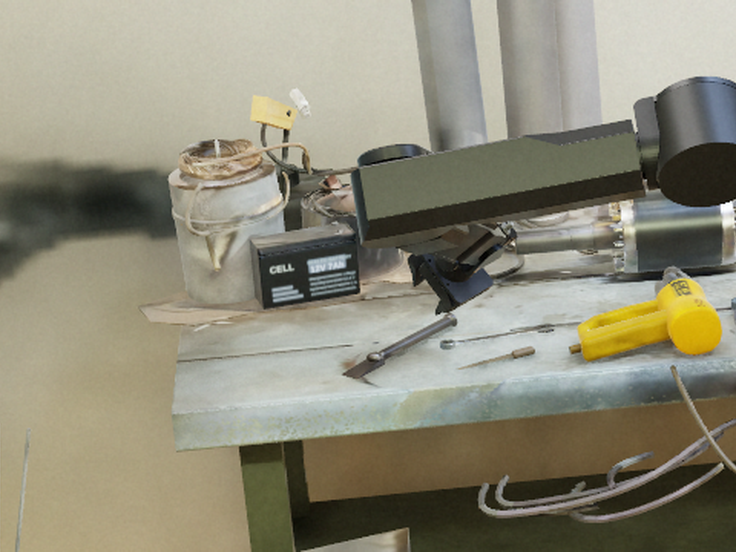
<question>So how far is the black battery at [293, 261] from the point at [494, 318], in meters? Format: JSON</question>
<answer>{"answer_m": 0.32}</answer>
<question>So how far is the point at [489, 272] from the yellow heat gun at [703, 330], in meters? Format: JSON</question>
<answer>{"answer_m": 0.50}</answer>
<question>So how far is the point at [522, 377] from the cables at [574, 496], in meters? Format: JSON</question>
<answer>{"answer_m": 0.18}</answer>
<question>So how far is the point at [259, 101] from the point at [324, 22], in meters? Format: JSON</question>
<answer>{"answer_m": 0.50}</answer>
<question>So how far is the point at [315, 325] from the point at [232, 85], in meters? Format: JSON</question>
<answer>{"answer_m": 0.81}</answer>
